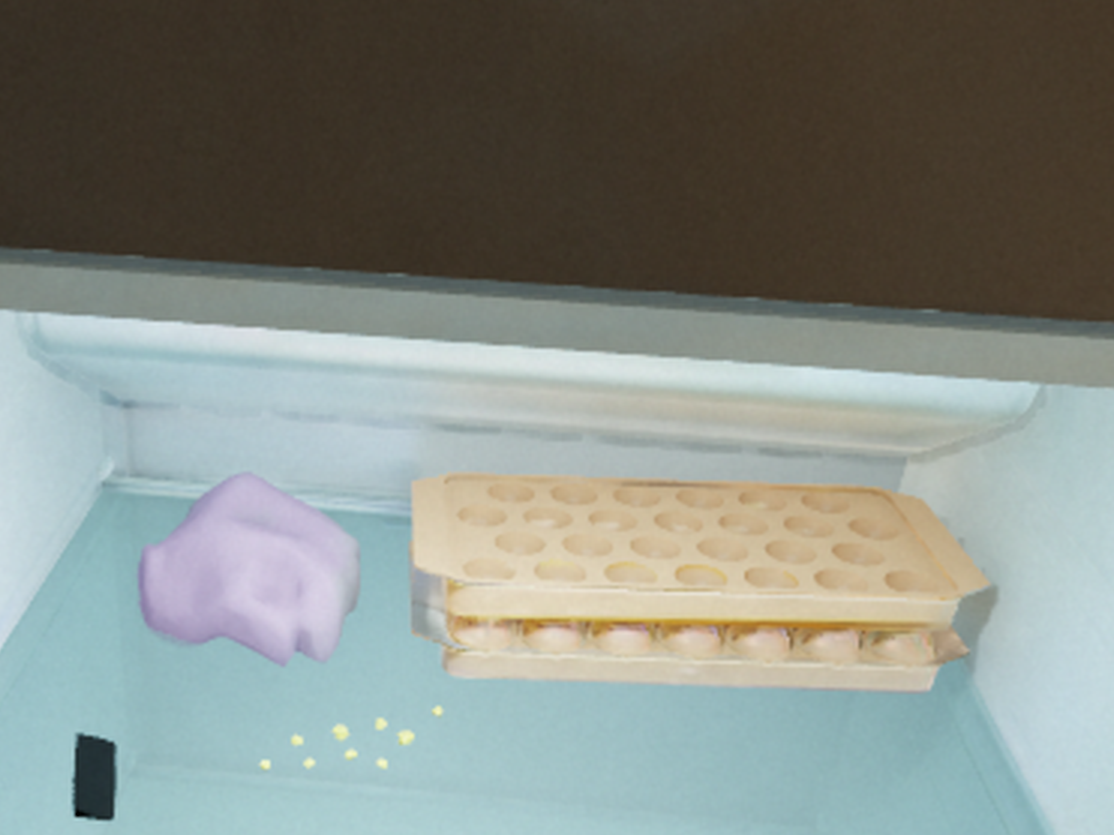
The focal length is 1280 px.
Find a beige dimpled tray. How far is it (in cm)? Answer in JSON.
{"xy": [704, 542], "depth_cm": 59.3}
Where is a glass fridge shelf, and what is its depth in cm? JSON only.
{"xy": [560, 791], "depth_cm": 50.8}
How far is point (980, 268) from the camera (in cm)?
17.6
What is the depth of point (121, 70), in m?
0.173
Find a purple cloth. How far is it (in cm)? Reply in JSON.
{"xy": [211, 572], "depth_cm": 57.2}
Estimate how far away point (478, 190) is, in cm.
17.7
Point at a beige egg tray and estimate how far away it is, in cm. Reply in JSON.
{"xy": [427, 608], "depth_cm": 59.1}
